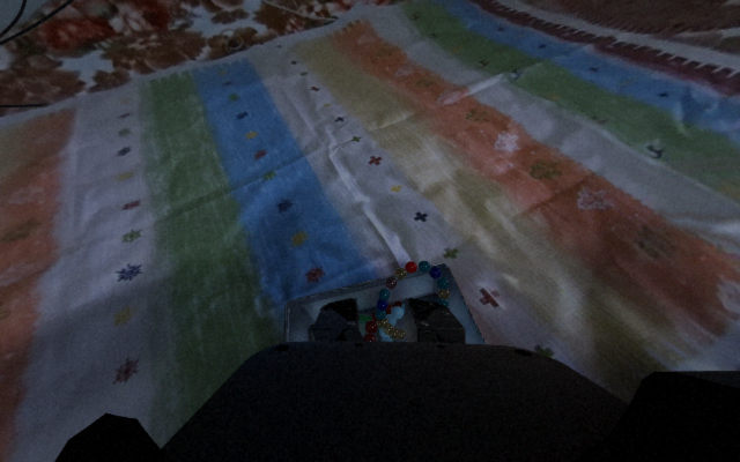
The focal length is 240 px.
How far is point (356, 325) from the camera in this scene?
0.418 ft

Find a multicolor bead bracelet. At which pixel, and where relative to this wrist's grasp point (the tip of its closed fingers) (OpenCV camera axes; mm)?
(441, 281), offset (47, -26, -6)

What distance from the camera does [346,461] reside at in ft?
0.11

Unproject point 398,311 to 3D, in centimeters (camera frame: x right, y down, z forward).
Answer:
(2.7, 7.8, 23.3)

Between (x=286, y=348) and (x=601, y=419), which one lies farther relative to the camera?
(x=286, y=348)

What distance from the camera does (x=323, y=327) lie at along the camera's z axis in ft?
0.41

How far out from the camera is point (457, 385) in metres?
0.05

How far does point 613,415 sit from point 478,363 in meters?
0.02

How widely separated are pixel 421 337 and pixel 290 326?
0.14 metres

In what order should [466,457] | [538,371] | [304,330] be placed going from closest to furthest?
[466,457], [538,371], [304,330]

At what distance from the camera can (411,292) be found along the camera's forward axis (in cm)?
24.9

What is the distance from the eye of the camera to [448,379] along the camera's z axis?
0.173ft

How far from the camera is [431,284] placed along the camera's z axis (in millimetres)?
246

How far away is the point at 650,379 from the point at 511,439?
37 millimetres

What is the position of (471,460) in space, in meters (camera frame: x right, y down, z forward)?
(0.014, 0.031, 0.033)

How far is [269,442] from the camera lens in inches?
1.41

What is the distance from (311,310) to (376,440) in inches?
8.28

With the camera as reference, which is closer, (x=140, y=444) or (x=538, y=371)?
(x=140, y=444)
